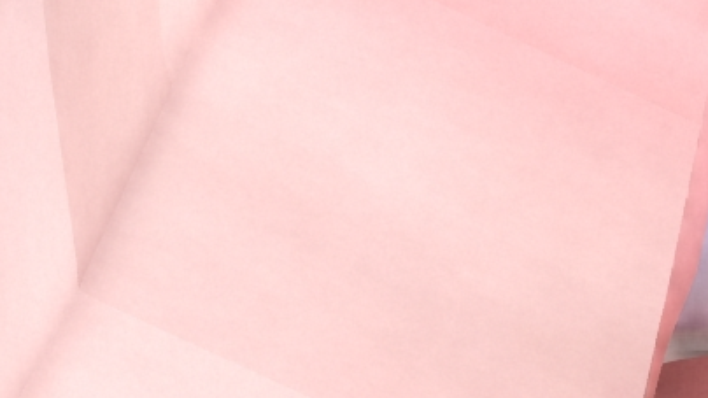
The range from the camera to the point at (x=346, y=162) is 663 mm.
The point at (x=34, y=276) sits 576 mm from the camera.
From where the picture was taken, the point at (x=27, y=134) is about 570 mm away.
